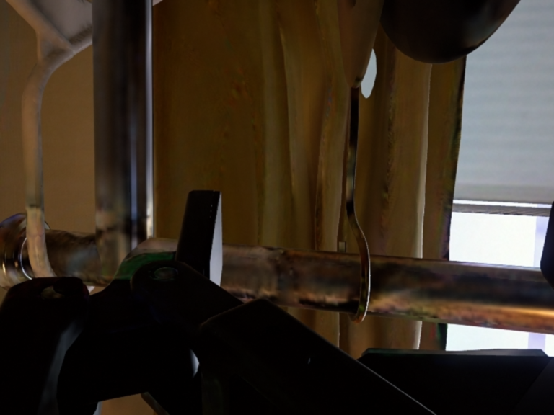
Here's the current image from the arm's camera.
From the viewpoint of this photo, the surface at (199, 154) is 1108 millimeters away.
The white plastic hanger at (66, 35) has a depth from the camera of 255 millimeters.
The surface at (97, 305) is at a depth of 114 millimeters.
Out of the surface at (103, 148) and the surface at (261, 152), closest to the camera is the surface at (103, 148).
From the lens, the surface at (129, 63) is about 244 millimeters away.
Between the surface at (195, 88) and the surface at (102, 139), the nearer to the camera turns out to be the surface at (102, 139).
